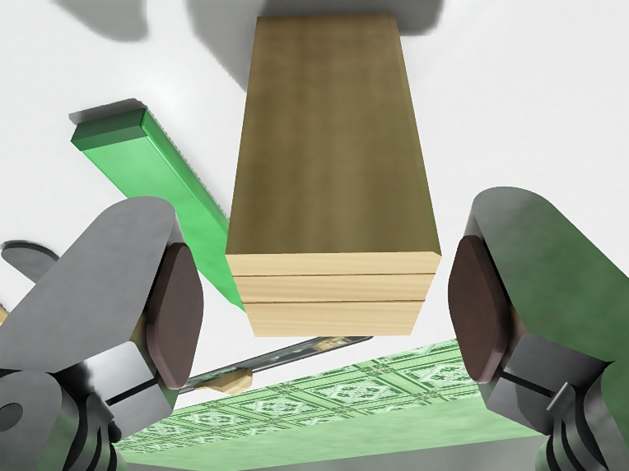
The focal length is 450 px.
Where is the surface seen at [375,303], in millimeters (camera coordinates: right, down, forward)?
(16, 18, 116)

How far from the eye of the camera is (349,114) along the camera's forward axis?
0.397ft

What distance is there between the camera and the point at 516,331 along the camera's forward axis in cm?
8.9

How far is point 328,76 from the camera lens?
131 millimetres

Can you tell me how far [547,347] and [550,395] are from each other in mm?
16

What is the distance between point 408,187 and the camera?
10.6 cm

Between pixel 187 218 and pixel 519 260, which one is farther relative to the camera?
pixel 187 218

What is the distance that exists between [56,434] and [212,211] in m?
0.16

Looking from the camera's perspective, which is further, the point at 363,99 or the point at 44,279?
the point at 363,99

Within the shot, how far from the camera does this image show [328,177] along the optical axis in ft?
0.35

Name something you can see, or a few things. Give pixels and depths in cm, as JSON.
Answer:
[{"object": "pale rectangular wood block", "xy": [361, 235], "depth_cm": 9.8}]

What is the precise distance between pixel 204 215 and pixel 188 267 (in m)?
0.11

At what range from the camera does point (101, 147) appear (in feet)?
0.61

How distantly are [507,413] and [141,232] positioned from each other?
9.8 cm

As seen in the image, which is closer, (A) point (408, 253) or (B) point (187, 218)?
(A) point (408, 253)

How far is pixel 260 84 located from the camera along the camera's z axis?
12.9 centimetres

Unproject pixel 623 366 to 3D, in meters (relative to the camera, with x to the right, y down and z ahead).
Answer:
(0.054, 0.023, 0.078)

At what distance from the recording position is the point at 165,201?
0.12 meters
